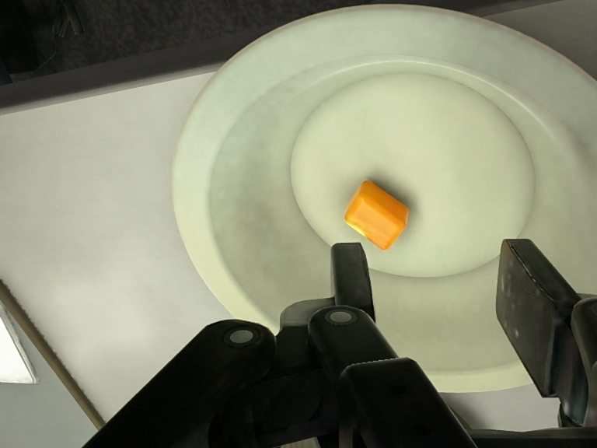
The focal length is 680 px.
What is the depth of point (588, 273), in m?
0.217
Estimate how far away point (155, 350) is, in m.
0.349
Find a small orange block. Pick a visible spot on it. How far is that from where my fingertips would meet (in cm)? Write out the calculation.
Where the fingertips would meet: at (424, 275), depth ~ 17.2 cm
Small orange block: at (375, 226), depth ~ 24.9 cm
Ahead = object depth - fingertip depth = 24.9 - 17.2 = 7.7 cm
Right of the fingertips ~ -0.4 cm
Down from the fingertips ~ -1.2 cm
Distance = sqrt(ahead**2 + right**2 + down**2) = sqrt(7.7**2 + (-0.4)**2 + (-1.2)**2) = 7.8 cm
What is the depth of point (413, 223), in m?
0.260
